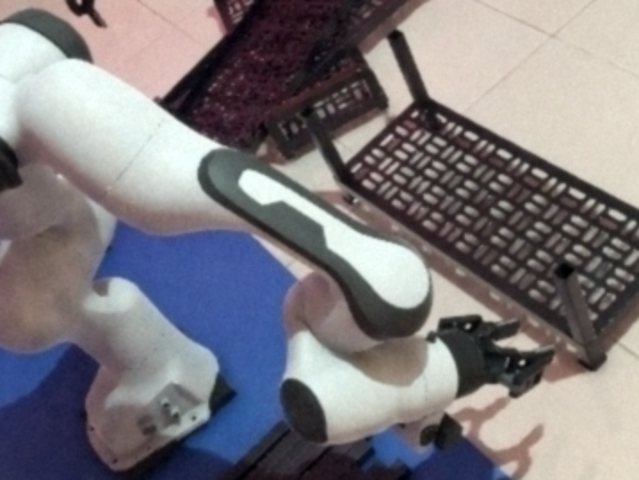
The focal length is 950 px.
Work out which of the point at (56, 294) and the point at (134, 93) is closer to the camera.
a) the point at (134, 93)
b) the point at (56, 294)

a) the point at (134, 93)

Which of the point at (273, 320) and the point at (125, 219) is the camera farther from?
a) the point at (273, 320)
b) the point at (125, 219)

a) the point at (273, 320)

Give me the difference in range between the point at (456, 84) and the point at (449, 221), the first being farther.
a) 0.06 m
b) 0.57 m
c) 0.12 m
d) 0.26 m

d) 0.26 m

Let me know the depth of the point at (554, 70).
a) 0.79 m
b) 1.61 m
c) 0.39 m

b) 1.61 m

